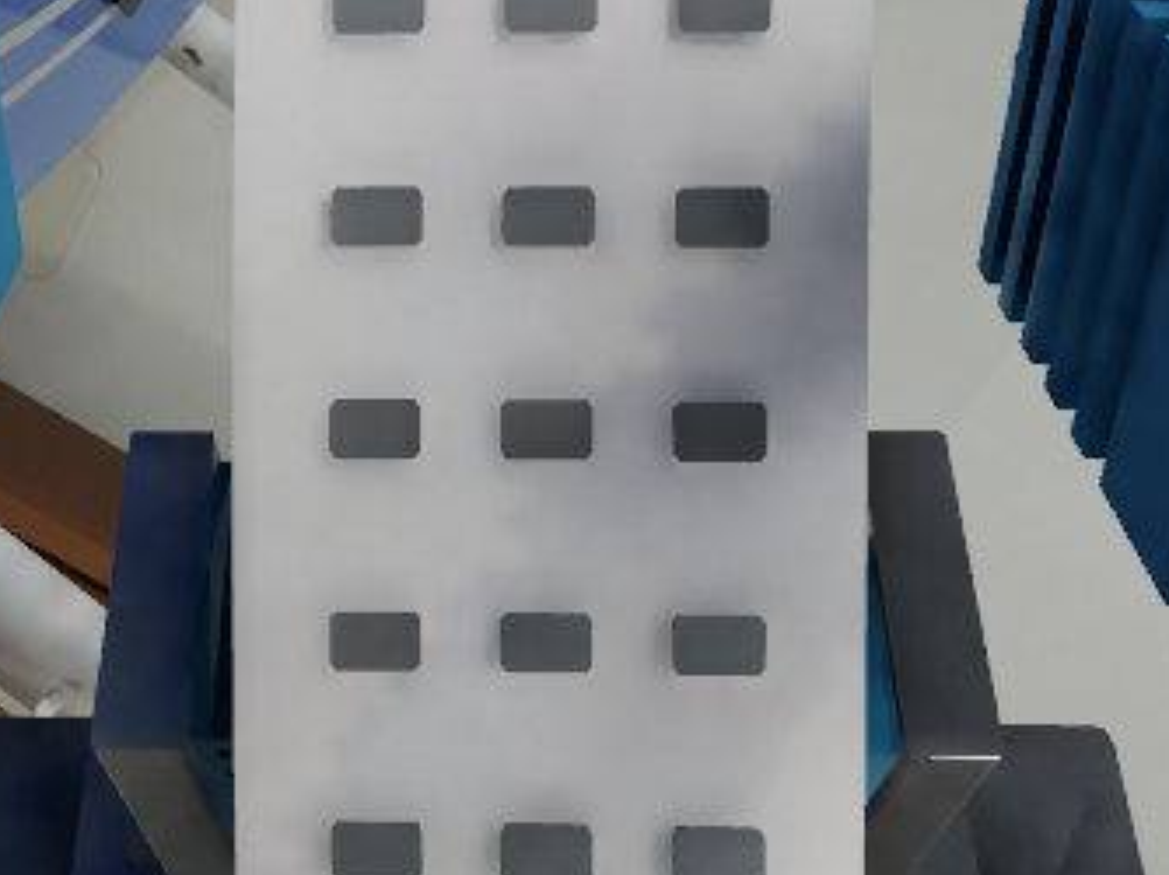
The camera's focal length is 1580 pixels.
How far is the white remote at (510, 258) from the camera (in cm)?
9.2
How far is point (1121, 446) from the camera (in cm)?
6.9
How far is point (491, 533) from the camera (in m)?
0.09
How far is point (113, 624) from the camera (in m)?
0.10
